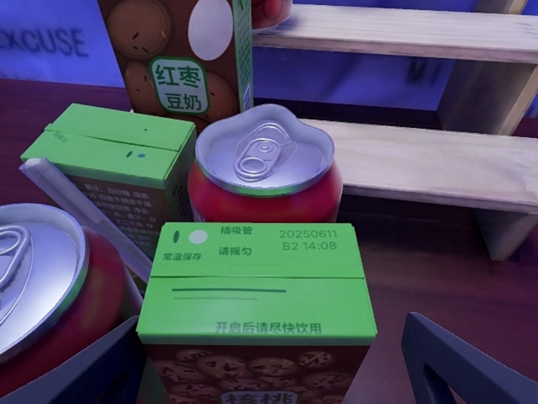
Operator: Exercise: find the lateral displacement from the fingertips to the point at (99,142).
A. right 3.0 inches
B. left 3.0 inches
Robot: B. left 3.0 inches
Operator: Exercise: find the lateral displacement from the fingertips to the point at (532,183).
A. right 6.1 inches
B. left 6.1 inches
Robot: A. right 6.1 inches
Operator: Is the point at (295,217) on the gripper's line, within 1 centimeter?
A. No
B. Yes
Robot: A. No
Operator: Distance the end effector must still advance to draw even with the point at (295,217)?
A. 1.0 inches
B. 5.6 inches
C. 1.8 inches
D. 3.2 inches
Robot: A. 1.0 inches
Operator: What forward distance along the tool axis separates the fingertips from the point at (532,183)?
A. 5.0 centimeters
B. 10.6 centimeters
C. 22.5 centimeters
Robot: B. 10.6 centimeters
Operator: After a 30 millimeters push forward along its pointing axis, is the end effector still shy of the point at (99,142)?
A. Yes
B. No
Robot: A. Yes
